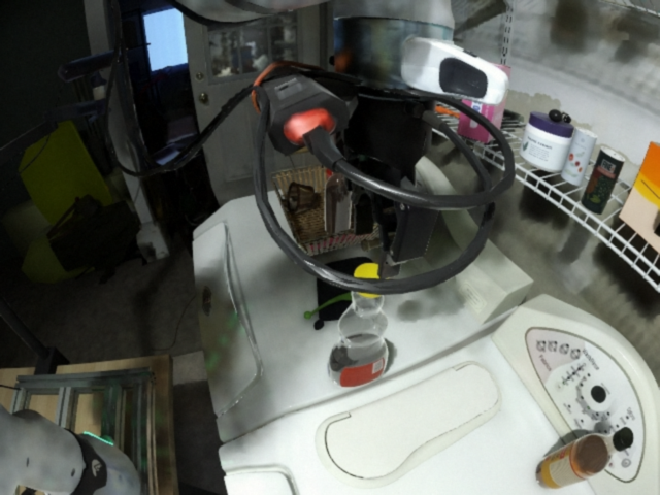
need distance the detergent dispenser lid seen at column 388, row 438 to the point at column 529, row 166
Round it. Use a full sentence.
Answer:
distance from the detergent dispenser lid seen at column 388, row 438 to the point at column 529, row 166 is roughly 76 cm
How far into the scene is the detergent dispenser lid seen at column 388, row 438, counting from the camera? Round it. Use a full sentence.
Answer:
Measured from the camera, the detergent dispenser lid seen at column 388, row 438 is 40 cm away.
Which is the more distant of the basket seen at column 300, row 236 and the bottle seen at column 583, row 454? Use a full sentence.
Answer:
Between the basket seen at column 300, row 236 and the bottle seen at column 583, row 454, the more distant from the lens is the basket.
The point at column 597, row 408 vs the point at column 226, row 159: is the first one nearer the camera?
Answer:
Yes
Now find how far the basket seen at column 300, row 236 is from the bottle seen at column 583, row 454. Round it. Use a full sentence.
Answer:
The vector from the bottle seen at column 583, row 454 to the basket seen at column 300, row 236 has a length of 74 cm.
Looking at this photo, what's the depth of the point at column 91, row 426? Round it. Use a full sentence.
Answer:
In camera coordinates, the point at column 91, row 426 has a depth of 45 cm.
